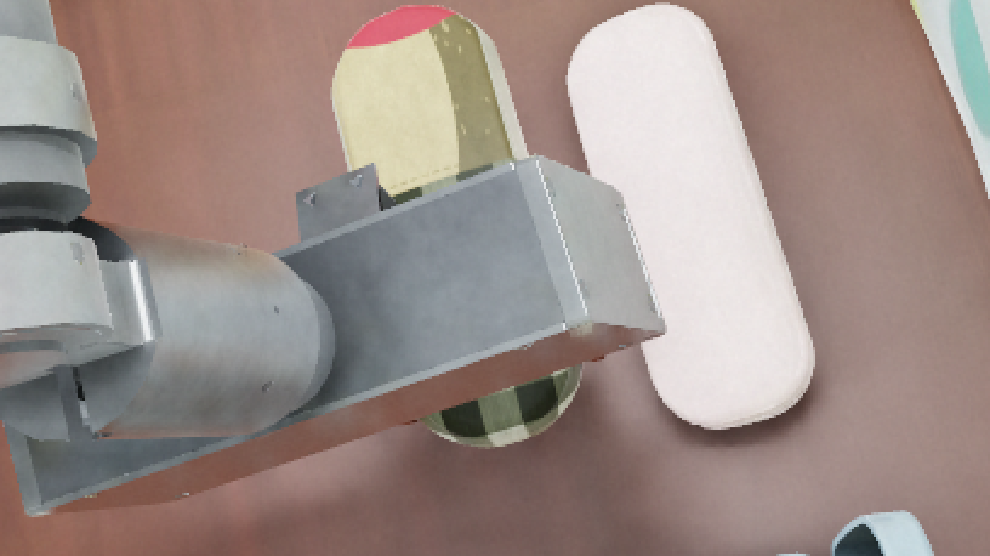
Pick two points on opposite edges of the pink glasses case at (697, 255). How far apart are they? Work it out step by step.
Actual span ~ 16.0 cm
Opposite edges: (620, 14), (751, 422)
Span in the image = sqrt((751 - 620)**2 + (422 - 14)**2) = 429 px
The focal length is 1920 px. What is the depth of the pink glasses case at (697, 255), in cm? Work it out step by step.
Distance = focal length * actual span / span in the image = 1920 * 16.0 / 429 = 71.6 cm
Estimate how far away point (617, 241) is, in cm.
51.6
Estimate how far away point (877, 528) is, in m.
0.60
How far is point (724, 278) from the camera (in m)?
0.67
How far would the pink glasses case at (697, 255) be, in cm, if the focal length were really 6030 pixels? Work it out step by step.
Distance = focal length * actual span / span in the image = 6030 * 16.0 / 429 = 224.9 cm
